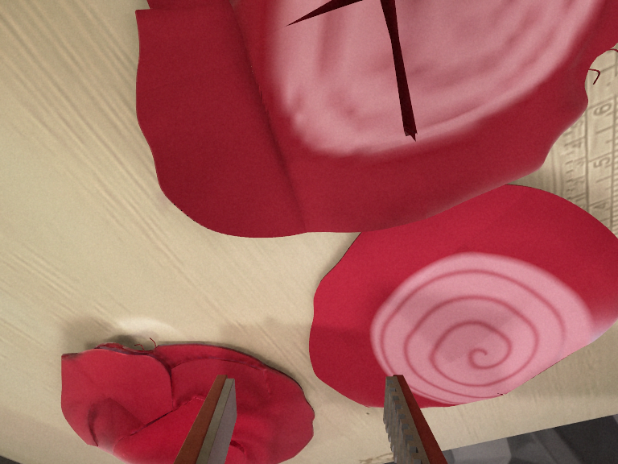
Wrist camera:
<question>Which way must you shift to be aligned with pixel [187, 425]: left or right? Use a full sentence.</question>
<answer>From the hand's current position, pixel [187, 425] is to the left.</answer>
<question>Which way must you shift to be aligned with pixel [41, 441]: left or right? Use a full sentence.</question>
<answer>From the hand's current position, pixel [41, 441] is to the left.</answer>
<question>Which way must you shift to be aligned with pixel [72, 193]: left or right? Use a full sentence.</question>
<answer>From the hand's current position, pixel [72, 193] is to the left.</answer>
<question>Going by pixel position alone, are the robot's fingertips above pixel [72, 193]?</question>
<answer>No.</answer>
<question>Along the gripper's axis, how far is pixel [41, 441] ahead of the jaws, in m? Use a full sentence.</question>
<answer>The remaining forward travel before the fingers are even with pixel [41, 441] is 0.126 m.</answer>
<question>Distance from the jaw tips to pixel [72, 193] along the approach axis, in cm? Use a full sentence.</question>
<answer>Depth-wise, along the approach, pixel [72, 193] lies in front of the fingers by 4.0 cm.</answer>
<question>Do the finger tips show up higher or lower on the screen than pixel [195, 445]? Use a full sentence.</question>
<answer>The finger tips are higher in the camera image.</answer>
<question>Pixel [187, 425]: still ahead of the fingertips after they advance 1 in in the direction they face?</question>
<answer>yes</answer>
